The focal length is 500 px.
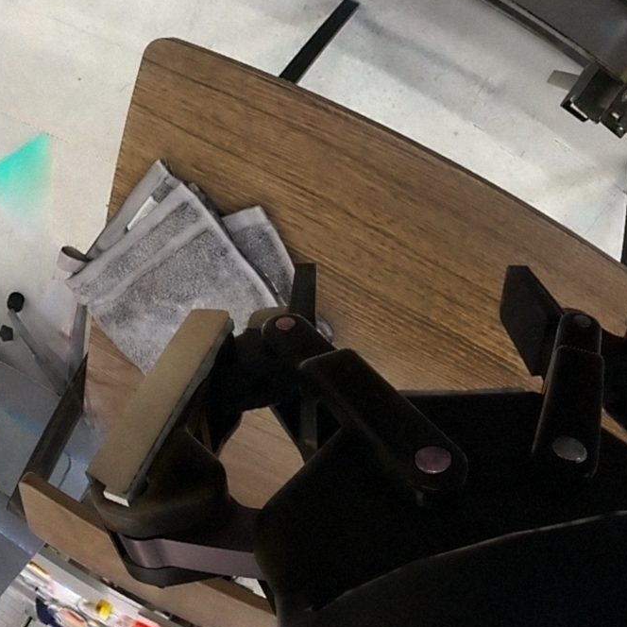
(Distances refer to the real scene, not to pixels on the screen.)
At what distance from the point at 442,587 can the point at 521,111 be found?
1.008m

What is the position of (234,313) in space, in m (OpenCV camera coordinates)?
(-0.060, 0.000, 0.372)

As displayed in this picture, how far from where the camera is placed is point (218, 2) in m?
0.891

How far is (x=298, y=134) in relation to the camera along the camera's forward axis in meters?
0.309

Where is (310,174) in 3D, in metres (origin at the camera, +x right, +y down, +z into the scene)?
(-0.002, -0.093, 0.321)

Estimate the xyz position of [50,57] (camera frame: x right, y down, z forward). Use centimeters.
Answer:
(-68.0, -65.6, 103.5)

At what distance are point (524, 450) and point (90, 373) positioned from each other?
1.627 ft

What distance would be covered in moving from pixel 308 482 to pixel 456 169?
261mm

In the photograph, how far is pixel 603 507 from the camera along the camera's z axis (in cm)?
7.1

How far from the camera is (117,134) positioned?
1110mm

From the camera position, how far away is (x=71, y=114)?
1.110 m

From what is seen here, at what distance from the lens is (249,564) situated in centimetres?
7.7

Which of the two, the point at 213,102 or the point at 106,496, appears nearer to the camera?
the point at 106,496

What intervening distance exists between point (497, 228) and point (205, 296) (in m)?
0.215

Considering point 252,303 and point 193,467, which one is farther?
point 252,303

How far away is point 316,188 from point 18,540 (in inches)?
38.86

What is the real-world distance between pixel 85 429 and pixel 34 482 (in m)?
0.828

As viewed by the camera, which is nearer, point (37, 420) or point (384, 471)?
point (384, 471)

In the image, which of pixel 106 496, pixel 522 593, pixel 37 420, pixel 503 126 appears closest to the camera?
pixel 522 593

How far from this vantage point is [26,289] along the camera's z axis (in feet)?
4.866

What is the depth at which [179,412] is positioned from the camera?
9.2cm

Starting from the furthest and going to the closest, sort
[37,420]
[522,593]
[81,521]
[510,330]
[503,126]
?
[37,420] → [503,126] → [81,521] → [510,330] → [522,593]

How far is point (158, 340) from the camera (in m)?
0.412
